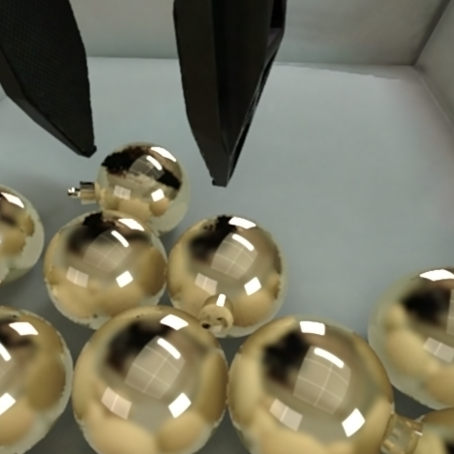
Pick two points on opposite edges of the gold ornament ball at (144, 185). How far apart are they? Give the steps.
True size ≈ 3.0 cm
Endpoints: (99, 166), (189, 204)
Size in pixels = √((189 - 99)² + (204 - 166)²) = 98 px
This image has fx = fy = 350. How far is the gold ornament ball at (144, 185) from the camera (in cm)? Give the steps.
Depth = focal length · true size / size in pixels = 350 · 3.0 / 98 = 10.7 cm
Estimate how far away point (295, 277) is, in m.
0.11
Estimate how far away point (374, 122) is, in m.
0.18
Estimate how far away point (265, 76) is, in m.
0.08
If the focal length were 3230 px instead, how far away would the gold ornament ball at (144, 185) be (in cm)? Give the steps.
Depth = focal length · true size / size in pixels = 3230 · 3.0 / 98 = 98.9 cm
